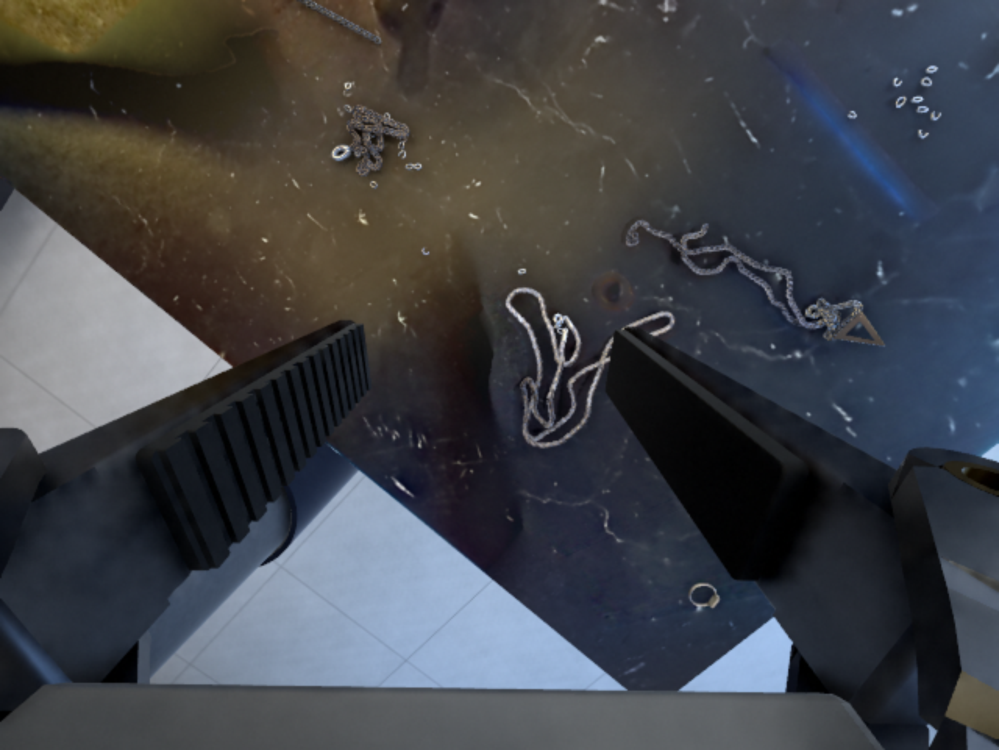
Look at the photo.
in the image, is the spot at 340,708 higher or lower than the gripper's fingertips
In the image, the spot at 340,708 appears lower than the gripper's fingertips.
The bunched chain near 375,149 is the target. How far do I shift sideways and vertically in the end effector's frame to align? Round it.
In the tool frame, pointing the fingers straight at the bunched chain near 375,149 calls for a shift of 0.06 metres to the left and 0.08 metres up.
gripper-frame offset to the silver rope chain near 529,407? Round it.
In the end effector's own frame, reaching the silver rope chain near 529,407 takes a move of 0.02 metres to the right, 0.06 metres down and 0.07 metres forward.
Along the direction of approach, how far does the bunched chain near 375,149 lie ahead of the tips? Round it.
0.11 metres more.
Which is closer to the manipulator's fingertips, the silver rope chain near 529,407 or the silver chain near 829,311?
The silver rope chain is the nearer one.
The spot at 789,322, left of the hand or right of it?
Right, no doubt.
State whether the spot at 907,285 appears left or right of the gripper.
Right.
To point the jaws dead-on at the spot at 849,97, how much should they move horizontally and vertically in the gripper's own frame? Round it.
0.19 metres to the right and 0.10 metres up should do it.
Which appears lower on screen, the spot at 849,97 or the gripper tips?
The gripper tips are lower in the image.
